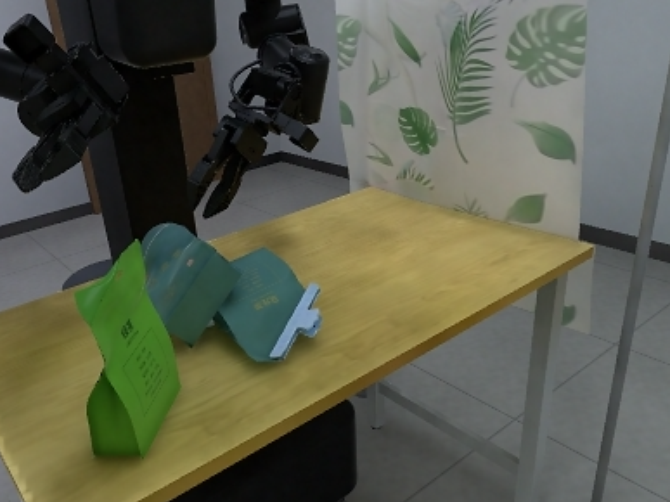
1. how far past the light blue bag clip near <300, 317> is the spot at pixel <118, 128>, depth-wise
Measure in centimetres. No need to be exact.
23 cm
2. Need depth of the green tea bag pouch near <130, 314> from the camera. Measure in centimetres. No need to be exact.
72 cm
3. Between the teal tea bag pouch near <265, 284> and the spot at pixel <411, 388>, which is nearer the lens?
the teal tea bag pouch near <265, 284>
